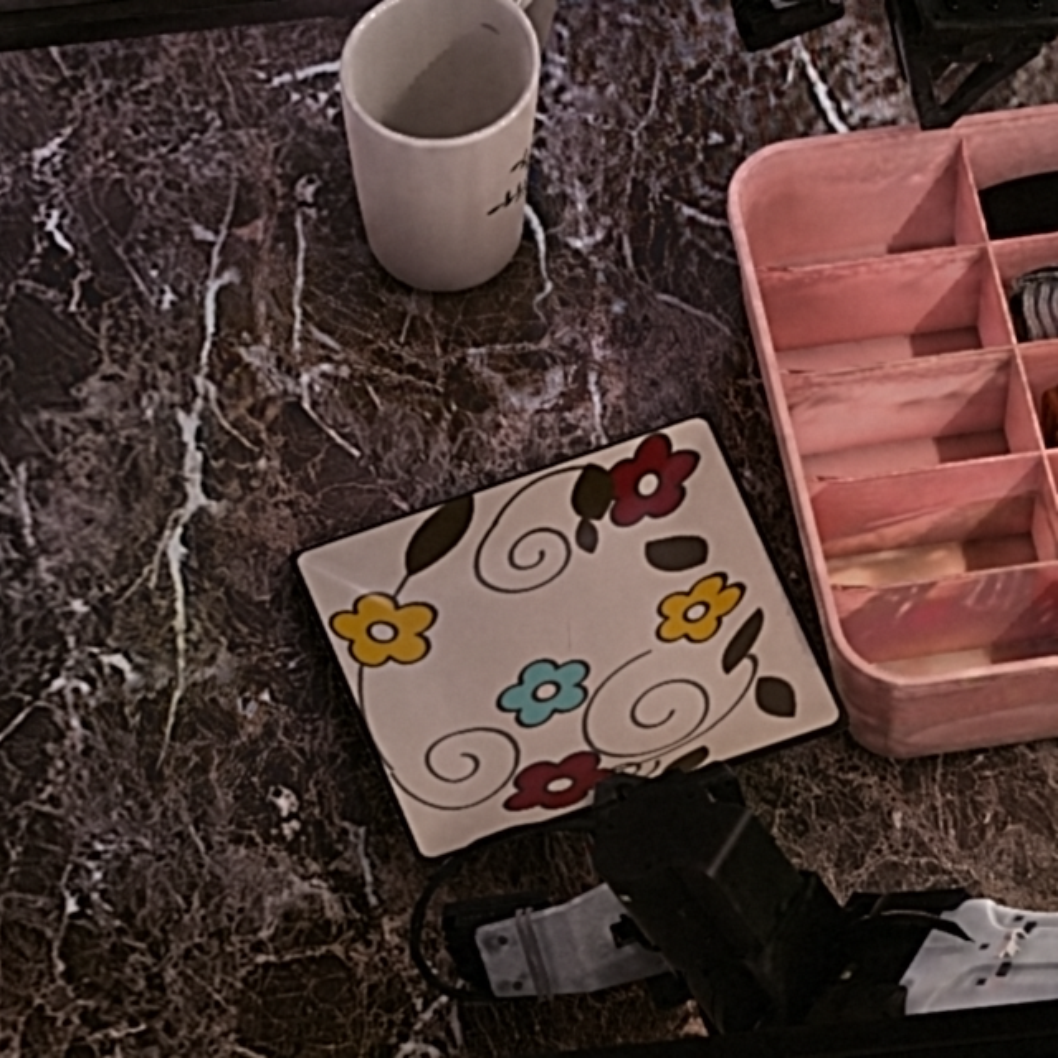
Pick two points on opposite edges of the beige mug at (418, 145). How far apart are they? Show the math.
Physical span ~ 8.5 cm
Edges: (349, 145), (530, 145)
Apparent span = 530 - 349 = 181 px
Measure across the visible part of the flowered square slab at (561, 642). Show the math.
Physical span ~ 20.6 cm
Edges: (354, 714), (781, 567)
Apparent span = sqrt((781 - 354)**2 + (714 - 567)**2) = 452 px
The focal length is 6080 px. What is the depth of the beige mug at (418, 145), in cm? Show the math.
Distance = focal length * physical span / apparent span = 6080 * 8.5 / 181 = 285.5 cm
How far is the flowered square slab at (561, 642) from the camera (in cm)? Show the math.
Distance = focal length * physical span / apparent span = 6080 * 20.6 / 452 = 277.1 cm
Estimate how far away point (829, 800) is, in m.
2.77
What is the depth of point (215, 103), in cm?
300.1
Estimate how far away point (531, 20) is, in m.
2.92
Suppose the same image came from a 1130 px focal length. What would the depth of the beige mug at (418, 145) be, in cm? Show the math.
Distance = focal length * physical span / apparent span = 1130 * 8.5 / 181 = 53.1 cm
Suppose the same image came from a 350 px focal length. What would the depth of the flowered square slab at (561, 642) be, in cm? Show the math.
Distance = focal length * physical span / apparent span = 350 * 20.6 / 452 = 16.0 cm
